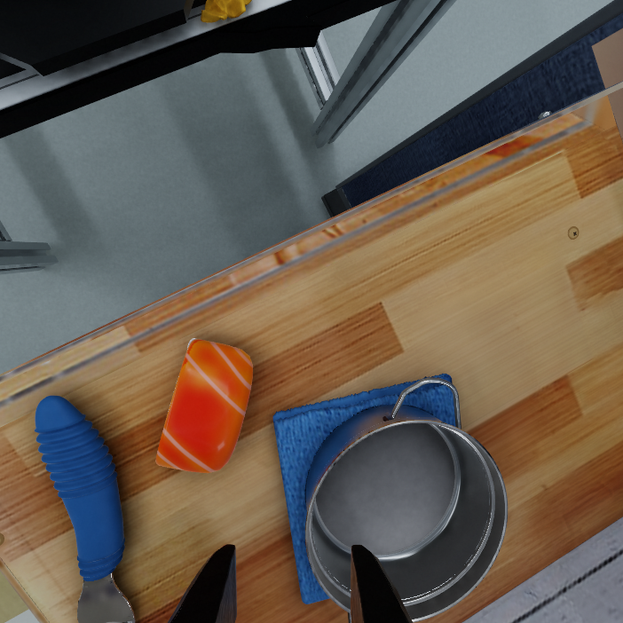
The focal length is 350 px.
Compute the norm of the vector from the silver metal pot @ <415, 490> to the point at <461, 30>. 0.901 metres
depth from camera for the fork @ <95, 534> 0.167 metres
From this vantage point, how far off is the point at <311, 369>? 0.189 metres
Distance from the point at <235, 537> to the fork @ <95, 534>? 0.068 metres
